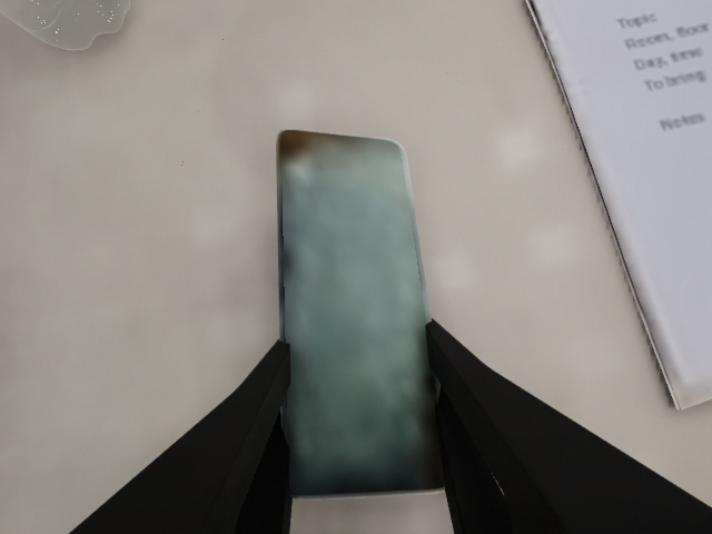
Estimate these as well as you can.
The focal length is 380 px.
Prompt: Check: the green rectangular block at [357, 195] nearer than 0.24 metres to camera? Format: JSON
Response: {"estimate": true}

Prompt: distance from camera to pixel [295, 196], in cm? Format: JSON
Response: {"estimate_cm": 11.1}

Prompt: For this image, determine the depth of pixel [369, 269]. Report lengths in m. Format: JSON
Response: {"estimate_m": 0.106}

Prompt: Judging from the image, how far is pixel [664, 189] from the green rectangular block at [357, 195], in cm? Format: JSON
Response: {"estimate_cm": 14.9}

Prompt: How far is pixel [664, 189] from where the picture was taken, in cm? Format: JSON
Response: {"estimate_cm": 16.8}

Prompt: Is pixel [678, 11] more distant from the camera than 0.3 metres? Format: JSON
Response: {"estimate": false}

